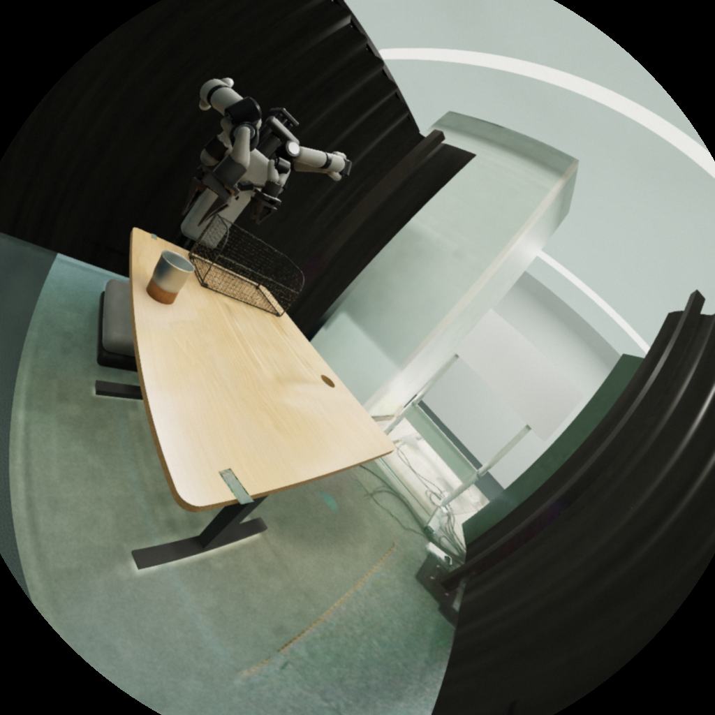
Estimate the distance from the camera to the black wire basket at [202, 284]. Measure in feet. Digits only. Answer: 2.1
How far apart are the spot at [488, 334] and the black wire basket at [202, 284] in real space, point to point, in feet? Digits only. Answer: 5.4
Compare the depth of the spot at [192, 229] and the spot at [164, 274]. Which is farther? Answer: spot at [192, 229]
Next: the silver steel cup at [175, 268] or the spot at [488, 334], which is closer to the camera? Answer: silver steel cup at [175, 268]
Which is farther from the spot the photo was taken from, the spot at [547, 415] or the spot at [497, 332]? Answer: spot at [497, 332]
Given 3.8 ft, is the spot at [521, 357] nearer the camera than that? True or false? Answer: false
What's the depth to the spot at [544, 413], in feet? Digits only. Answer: 4.7
